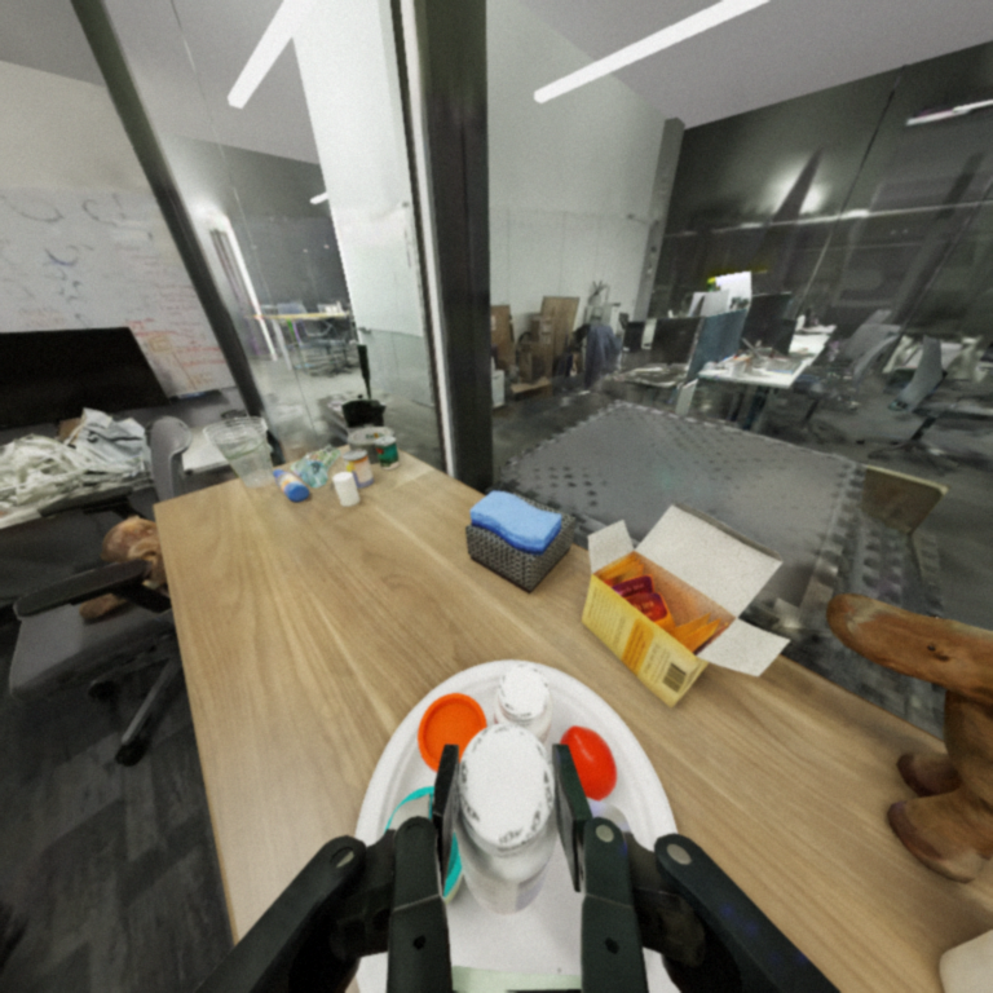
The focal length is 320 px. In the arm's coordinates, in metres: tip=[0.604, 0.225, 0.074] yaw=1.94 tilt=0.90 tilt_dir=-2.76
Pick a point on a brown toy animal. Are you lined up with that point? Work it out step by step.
Brown toy animal: at (966, 807)
Spot straight below the gripper: (505, 817)
Gap right in the picture ≈ 0.283 m
Gap up in the picture ≈ 0.012 m
Picture right, in the arm's axes = (cos(yaw), sin(yaw)) = (cos(1.94), sin(1.94)) = (-0.361, 0.933)
Picture up, in the arm's axes = (-sin(yaw), cos(yaw)) = (-0.933, -0.361)
Move = gap right * picture right + gap up * picture up = 0.283 * (-0.361, 0.933) + 0.012 * (-0.933, -0.361) = (-0.113, 0.260) m
Target = tip + move = (0.604, 0.225) + (-0.113, 0.260) = (0.491, 0.485) m
Distance to move = sqrt((-0.113)^2 + 0.260^2) = 0.283 m
Lined up (within 0.02 m)? 0.283 >= 0.02, so no
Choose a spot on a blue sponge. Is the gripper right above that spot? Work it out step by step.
Blue sponge: at (491, 510)
Spot straight below the gripper: (505, 817)
Gap right in the picture ≈ -0.011 m
Gap up in the picture ≈ 0.295 m
Picture right, in the arm's axes = (cos(yaw), sin(yaw)) = (cos(1.94), sin(1.94)) = (-0.361, 0.933)
Picture up, in the arm's axes = (-sin(yaw), cos(yaw)) = (-0.933, -0.361)
Move = gap right * picture right + gap up * picture up = -0.011 * (-0.361, 0.933) + 0.295 * (-0.933, -0.361) = (-0.271, -0.117) m
Target = tip + move = (0.604, 0.225) + (-0.271, -0.117) = (0.333, 0.108) m
Distance to move = sqrt((-0.271)^2 + (-0.117)^2) = 0.295 m
Lined up (within 0.02 m)? 0.295 >= 0.02, so no
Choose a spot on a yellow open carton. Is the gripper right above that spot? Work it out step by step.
Yellow open carton: at (724, 586)
Spot straight below the gripper: (505, 817)
Gap right in the picture ≈ 0.211 m
Gap up in the picture ≈ 0.158 m
Picture right, in the arm's axes = (cos(yaw), sin(yaw)) = (cos(1.94), sin(1.94)) = (-0.361, 0.933)
Picture up, in the arm's axes = (-sin(yaw), cos(yaw)) = (-0.933, -0.361)
Move = gap right * picture right + gap up * picture up = 0.211 * (-0.361, 0.933) + 0.158 * (-0.933, -0.361) = (-0.224, 0.140) m
Target = tip + move = (0.604, 0.225) + (-0.224, 0.140) = (0.380, 0.365) m
Distance to move = sqrt((-0.224)^2 + 0.140^2) = 0.264 m
Lined up (within 0.02 m)? 0.264 >= 0.02, so no
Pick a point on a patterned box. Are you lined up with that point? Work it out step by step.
Patterned box: at (477, 544)
Spot straight below the gripper: (505, 817)
Gap right in the picture ≈ -0.032 m
Gap up in the picture ≈ 0.278 m
Picture right, in the arm's axes = (cos(yaw), sin(yaw)) = (cos(1.94), sin(1.94)) = (-0.361, 0.933)
Picture up, in the arm's axes = (-sin(yaw), cos(yaw)) = (-0.933, -0.361)
Move = gap right * picture right + gap up * picture up = -0.032 * (-0.361, 0.933) + 0.278 * (-0.933, -0.361) = (-0.248, -0.130) m
Target = tip + move = (0.604, 0.225) + (-0.248, -0.130) = (0.356, 0.095) m
Distance to move = sqrt((-0.248)^2 + (-0.130)^2) = 0.280 m
Lined up (within 0.02 m)? 0.280 >= 0.02, so no
